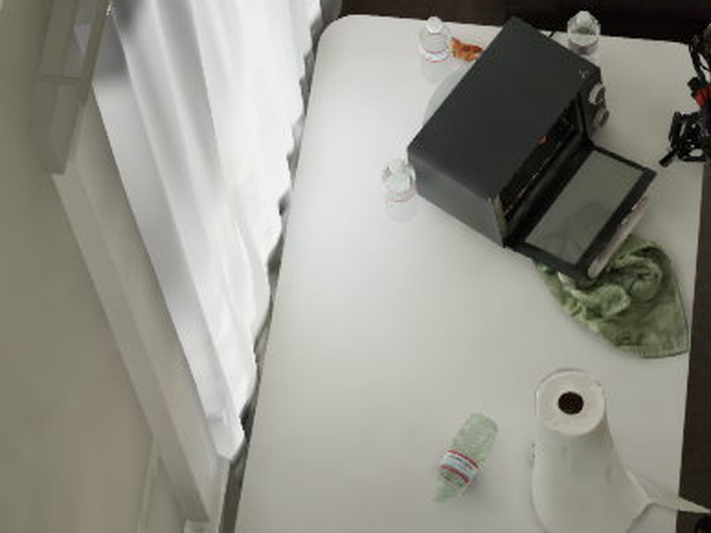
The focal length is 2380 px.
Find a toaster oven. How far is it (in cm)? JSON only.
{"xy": [575, 219], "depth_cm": 458.3}
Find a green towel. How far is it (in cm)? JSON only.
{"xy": [636, 282], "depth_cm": 455.0}
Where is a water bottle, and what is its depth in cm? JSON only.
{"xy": [440, 52], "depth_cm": 466.2}
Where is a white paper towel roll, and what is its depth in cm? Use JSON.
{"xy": [575, 464], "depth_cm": 418.0}
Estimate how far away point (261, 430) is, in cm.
441.9
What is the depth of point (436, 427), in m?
4.430
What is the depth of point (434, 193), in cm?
457.4
